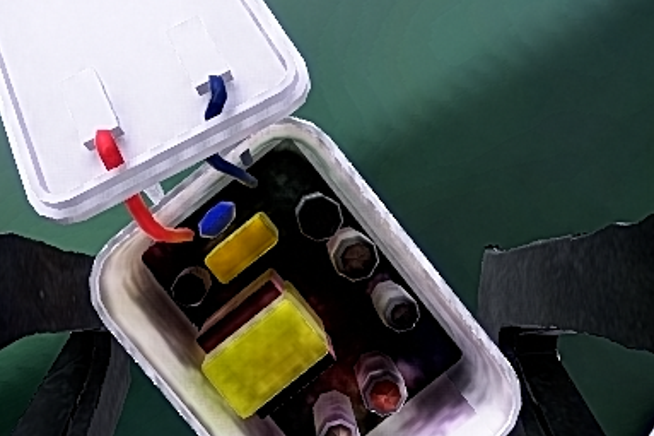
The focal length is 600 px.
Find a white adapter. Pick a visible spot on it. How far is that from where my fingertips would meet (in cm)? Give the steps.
Where the fingertips would meet: pixel (305, 298), depth: about 9.2 cm
White adapter: pixel (289, 303), depth: about 7.6 cm
Ahead = object depth - fingertip depth = 7.6 - 9.2 = -1.6 cm
Right of the fingertips: about -0.2 cm
Down from the fingertips: about -0.2 cm
Total distance = sqrt(ahead^2 + right^2 + down^2) = sqrt((-1.6)^2 + (-0.2)^2 + (-0.2)^2) = 1.6 cm
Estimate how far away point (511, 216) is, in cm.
21.8
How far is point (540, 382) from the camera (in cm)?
7.6
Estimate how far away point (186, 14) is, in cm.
6.9
